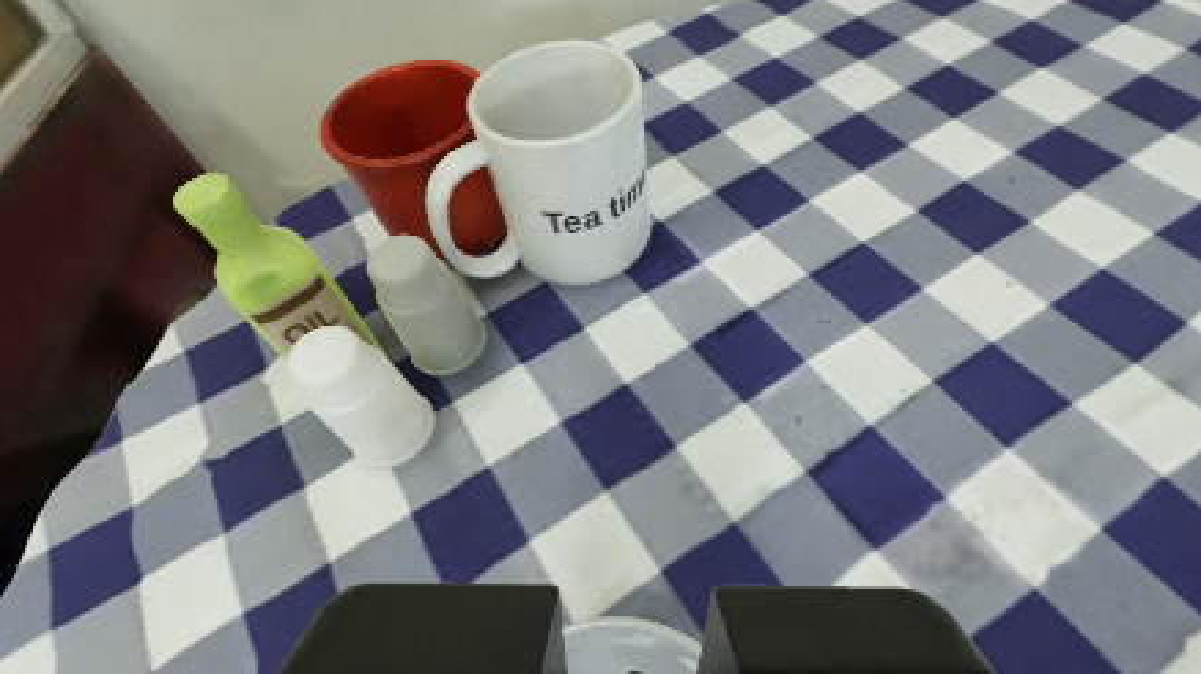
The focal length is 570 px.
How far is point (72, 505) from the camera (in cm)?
29.2
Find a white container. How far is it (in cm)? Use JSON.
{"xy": [377, 428], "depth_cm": 25.9}
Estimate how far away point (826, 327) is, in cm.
30.0
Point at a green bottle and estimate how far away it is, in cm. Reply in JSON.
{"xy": [292, 278], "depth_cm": 24.6}
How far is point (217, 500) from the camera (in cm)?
28.7
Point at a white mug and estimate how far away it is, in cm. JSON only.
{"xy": [536, 110], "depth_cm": 31.8}
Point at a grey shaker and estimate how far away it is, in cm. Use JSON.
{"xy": [396, 267], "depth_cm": 25.7}
